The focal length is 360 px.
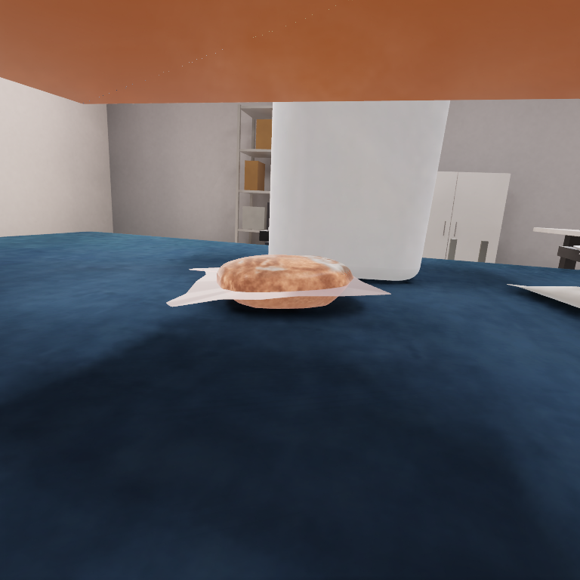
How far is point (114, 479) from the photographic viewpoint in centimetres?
7.2

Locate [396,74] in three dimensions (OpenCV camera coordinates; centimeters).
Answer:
(2.6, -5.3, 9.0)

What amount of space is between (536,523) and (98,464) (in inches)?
3.42

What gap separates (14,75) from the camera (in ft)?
0.39

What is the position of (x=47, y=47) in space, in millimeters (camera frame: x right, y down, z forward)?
(-61, -61, 91)

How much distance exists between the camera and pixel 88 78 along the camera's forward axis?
0.378ft

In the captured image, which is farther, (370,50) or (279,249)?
(279,249)

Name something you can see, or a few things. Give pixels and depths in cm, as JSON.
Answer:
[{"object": "brown bread", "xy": [246, 276], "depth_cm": 18.3}]

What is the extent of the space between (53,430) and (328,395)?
0.07 metres

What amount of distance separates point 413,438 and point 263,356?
2.44 inches

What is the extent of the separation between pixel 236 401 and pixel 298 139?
0.22 meters

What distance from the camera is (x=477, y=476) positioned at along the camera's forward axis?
7.9 cm

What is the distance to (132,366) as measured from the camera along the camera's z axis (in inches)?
4.80

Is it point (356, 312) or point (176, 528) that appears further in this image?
point (356, 312)

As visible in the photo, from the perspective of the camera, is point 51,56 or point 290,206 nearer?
point 51,56

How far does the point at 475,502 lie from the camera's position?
0.235ft

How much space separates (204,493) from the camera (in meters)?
0.07

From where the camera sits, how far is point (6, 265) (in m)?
0.28
